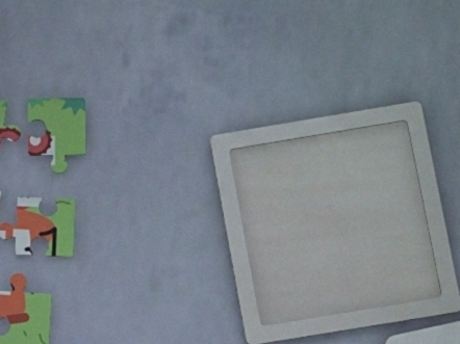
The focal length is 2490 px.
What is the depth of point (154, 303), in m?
1.254
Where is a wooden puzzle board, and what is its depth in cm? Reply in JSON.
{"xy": [336, 184], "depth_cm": 125.5}
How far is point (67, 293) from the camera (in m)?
1.260
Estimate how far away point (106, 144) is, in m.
1.274
